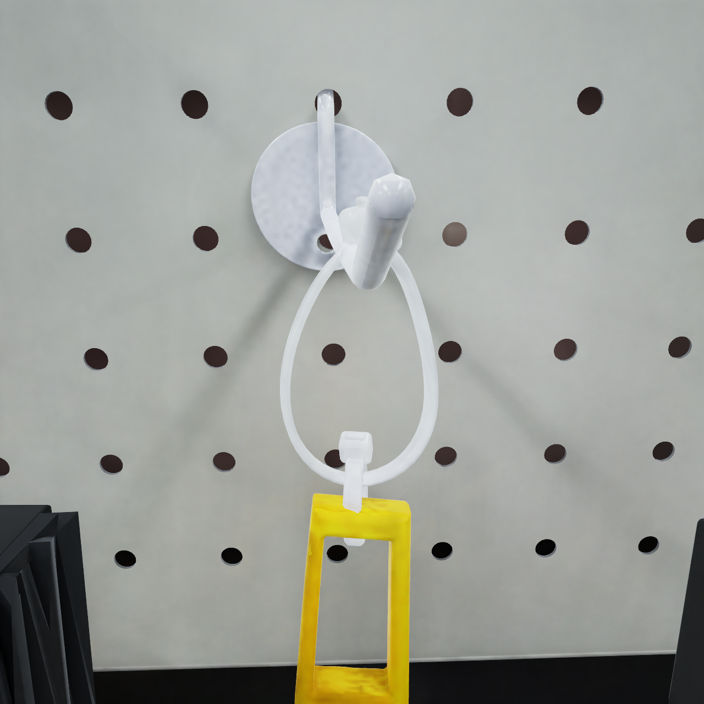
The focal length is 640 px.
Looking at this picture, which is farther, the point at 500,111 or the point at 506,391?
the point at 506,391

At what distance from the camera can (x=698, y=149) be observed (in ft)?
0.48

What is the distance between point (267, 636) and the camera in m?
0.18

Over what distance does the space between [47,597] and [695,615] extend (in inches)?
2.87

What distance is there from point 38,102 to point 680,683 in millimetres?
155

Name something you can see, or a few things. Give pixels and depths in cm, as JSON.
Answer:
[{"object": "paint roller", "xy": [329, 509], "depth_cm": 8.3}]

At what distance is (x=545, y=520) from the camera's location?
0.577 feet

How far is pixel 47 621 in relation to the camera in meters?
0.07

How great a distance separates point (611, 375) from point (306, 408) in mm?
78

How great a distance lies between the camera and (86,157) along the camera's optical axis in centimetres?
14.2

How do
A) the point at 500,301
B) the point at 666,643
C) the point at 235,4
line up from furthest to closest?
the point at 666,643 > the point at 500,301 > the point at 235,4

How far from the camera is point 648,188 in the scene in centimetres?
14.8

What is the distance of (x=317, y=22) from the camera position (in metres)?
0.14

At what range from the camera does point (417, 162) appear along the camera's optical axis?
14.5cm

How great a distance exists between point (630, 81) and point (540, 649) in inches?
6.11

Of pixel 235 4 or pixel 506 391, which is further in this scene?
pixel 506 391

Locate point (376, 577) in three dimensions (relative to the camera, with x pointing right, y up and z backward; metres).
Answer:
(0.007, -0.063, -0.180)

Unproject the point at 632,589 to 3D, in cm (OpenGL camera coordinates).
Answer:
(8.0, -6.8, -18.4)
